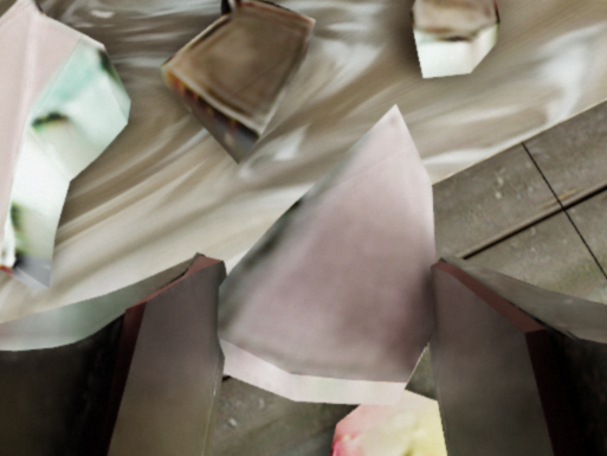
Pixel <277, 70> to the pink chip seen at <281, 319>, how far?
Approximately 84 millimetres
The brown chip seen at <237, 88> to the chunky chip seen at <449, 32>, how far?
Approximately 57 millimetres
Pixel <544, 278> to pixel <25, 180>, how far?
Approximately 302 millimetres
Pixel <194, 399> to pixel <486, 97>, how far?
Approximately 127 millimetres
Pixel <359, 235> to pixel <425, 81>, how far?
Approximately 85 millimetres
